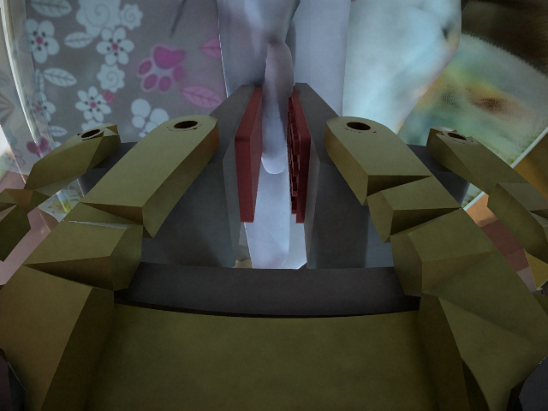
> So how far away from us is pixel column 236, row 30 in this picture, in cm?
8.2cm
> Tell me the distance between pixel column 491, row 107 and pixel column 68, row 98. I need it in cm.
22.7cm
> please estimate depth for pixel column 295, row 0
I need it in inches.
2.9in
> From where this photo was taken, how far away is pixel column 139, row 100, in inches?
5.6in
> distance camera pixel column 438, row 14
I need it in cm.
10.2cm
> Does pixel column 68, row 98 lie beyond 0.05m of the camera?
yep
